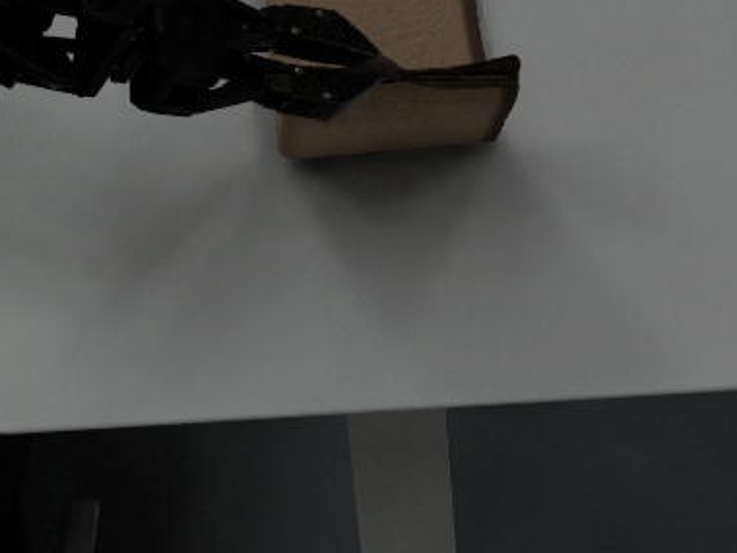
**depth from camera for the surface at (222, 243)
Give it in m. A rough figure will do. Digits only.**
2.2

**depth from camera for the surface at (266, 548)
Give it in m. A rough figure will do. Digits only.**
3.1

**depth from camera for the surface at (445, 361)
Give it in m. A rough figure will do. Digits only.**
2.1

**depth from camera for the surface at (14, 224)
Give it in m. A rough figure will do. Digits only.**
2.3

**depth from camera for the surface at (704, 255)
Give it in m. A rough figure will do. Digits only.**
2.2

**depth from camera for the surface at (724, 2)
Give it in m. A rough figure will do. Digits only.**
2.4

**what is distance between the surface at (222, 243) and the surface at (266, 548)
Give it in m. A rough figure will do. Digits only.**
0.9

**Less than 1.3 m between the lens and the surface at (594, 534)? Yes or no?**
no

